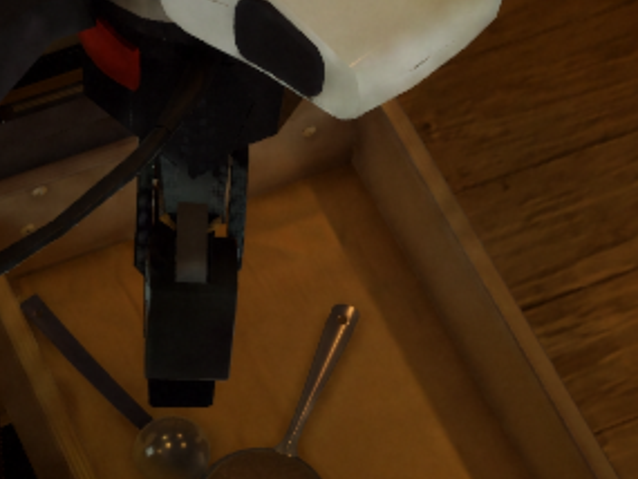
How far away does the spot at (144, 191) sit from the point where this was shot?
0.75 metres.

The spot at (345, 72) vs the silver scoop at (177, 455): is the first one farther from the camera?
No.

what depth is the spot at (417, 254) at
1.43 metres.

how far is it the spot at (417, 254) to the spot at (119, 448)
0.21 metres.

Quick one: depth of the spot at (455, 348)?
1.42 metres.

